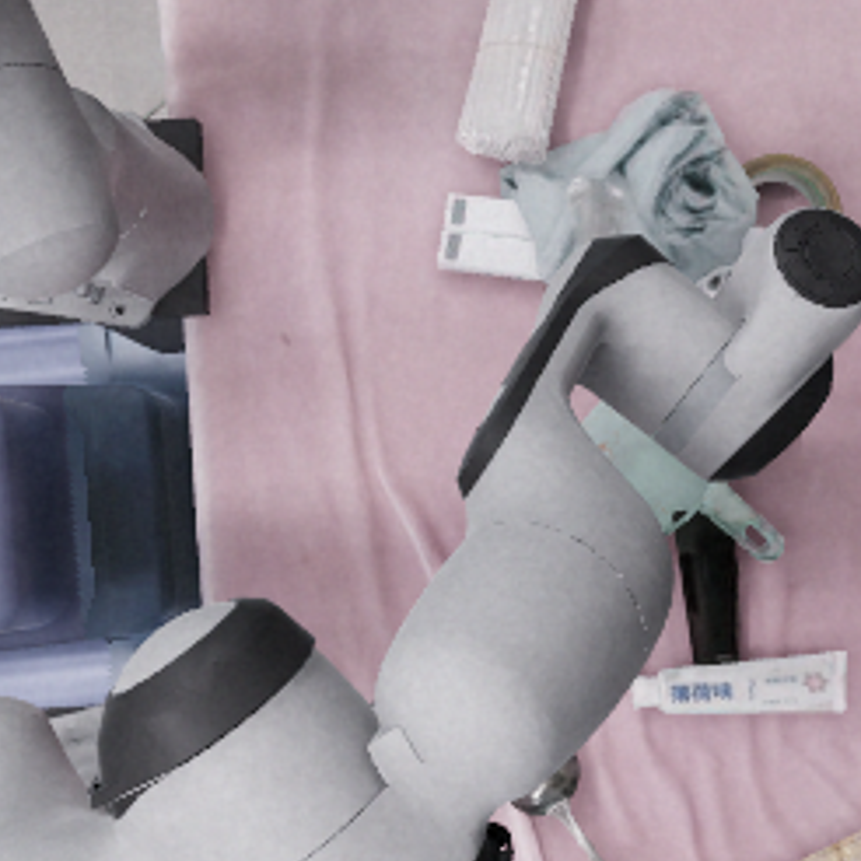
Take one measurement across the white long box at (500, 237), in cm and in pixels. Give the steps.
Actual span ~ 8.1 cm
Endpoints: (441, 231), (534, 241)
Span in pixels = sqrt((534 - 441)**2 + (241 - 231)**2) = 94 px
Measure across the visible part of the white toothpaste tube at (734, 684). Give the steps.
Actual span ~ 16.4 cm
Endpoints: (658, 688), (846, 680)
Span in pixels = sqrt((846 - 658)**2 + (688 - 680)**2) = 188 px
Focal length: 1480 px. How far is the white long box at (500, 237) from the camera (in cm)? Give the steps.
Distance = focal length * actual span / span in pixels = 1480 * 8.1 / 94 = 127.5 cm
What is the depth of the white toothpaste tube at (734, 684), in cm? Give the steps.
Distance = focal length * actual span / span in pixels = 1480 * 16.4 / 188 = 129.1 cm
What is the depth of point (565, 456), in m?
0.762
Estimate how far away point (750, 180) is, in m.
1.261
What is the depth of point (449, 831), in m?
0.666
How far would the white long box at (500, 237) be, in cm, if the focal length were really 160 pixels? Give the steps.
Distance = focal length * actual span / span in pixels = 160 * 8.1 / 94 = 13.8 cm
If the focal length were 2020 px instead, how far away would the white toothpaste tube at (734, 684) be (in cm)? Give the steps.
Distance = focal length * actual span / span in pixels = 2020 * 16.4 / 188 = 176.2 cm
